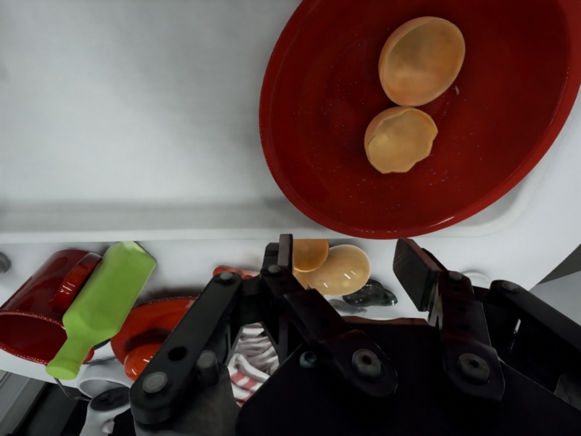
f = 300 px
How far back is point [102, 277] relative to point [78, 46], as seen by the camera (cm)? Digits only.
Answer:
6.8
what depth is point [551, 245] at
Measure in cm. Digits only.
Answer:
29.6
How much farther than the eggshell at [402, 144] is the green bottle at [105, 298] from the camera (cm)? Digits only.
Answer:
3.8
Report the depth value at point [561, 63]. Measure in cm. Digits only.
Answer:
14.5
